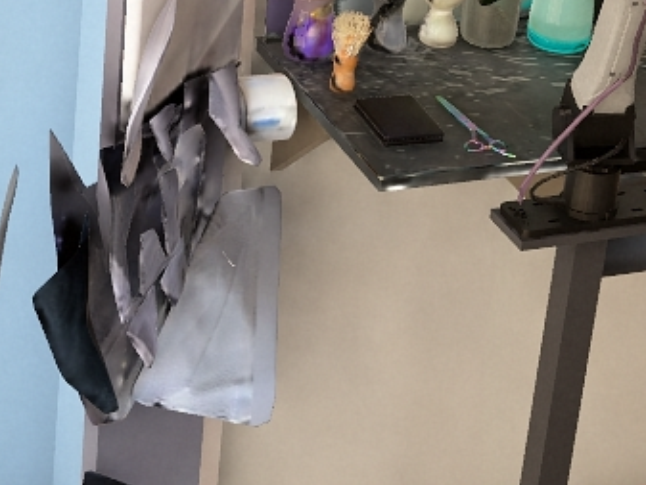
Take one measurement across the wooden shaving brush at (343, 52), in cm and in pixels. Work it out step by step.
True size ≈ 10.3 cm
Edges: (332, 89), (357, 11)
Apparent size = sqrt((357 - 332)^2 + (89 - 11)^2) = 82 px
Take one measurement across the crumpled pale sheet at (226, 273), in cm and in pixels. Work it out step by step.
True size ≈ 29.0 cm
Edges: (199, 415), (243, 190)
Apparent size = sqrt((243 - 199)^2 + (415 - 190)^2) = 229 px
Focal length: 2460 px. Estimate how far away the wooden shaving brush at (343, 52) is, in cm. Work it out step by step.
Depth = focal length * true size / apparent size = 2460 * 10.3 / 82 = 309.0 cm
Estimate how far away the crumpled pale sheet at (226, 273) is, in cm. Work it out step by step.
Depth = focal length * true size / apparent size = 2460 * 29.0 / 229 = 311.5 cm
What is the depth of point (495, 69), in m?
3.213
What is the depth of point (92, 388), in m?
2.980
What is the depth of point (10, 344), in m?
3.791
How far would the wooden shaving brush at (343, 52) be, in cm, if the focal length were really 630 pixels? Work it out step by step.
Depth = focal length * true size / apparent size = 630 * 10.3 / 82 = 79.1 cm
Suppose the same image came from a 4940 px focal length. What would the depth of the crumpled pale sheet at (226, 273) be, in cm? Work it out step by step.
Depth = focal length * true size / apparent size = 4940 * 29.0 / 229 = 625.6 cm
